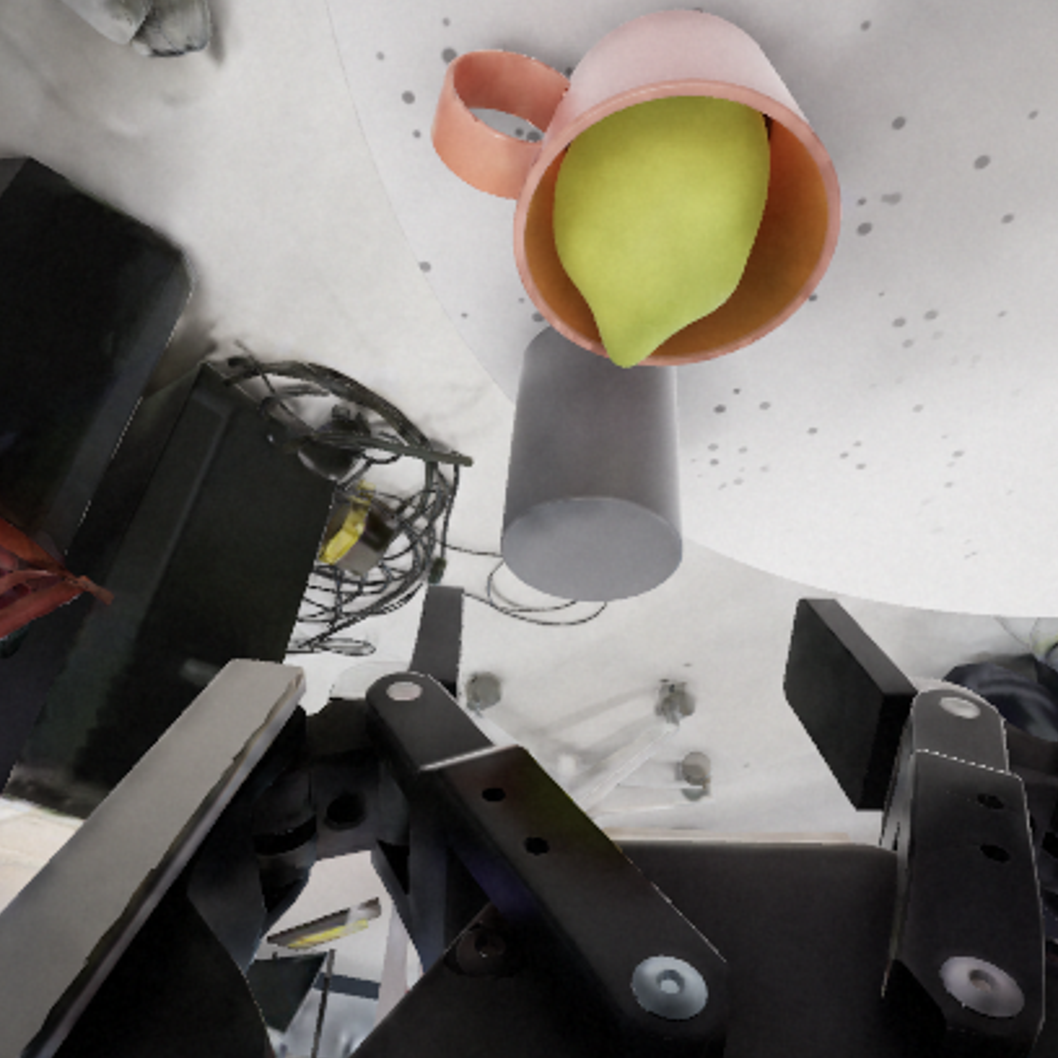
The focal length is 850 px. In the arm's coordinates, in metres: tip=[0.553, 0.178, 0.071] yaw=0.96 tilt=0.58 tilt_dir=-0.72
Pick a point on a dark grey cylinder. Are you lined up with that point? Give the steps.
Dark grey cylinder: pixel (582, 525)
Going straight down, the gripper lands at: (625, 506)
Offset right in the image ≈ -0.008 m
Offset up in the image ≈ -0.009 m
Image right, in the arm's axes = (cos(yaw), sin(yaw)) = (cos(0.96), sin(0.96)) = (0.574, 0.819)
Image up, in the arm's axes = (-sin(yaw), cos(yaw)) = (-0.819, 0.574)
Move = offset right × image right + offset up × image up = -0.008 × (0.574, 0.819) + (-0.009) × (-0.819, 0.574) = (0.003, -0.012) m
New position = tip + move = (0.553, 0.178) + (0.003, -0.012) = (0.556, 0.166) m
Length of the move = √(0.003² + (-0.012)²) = 0.012 m
Lined up (within 0.02 m)? 0.012 < 0.02, so yes
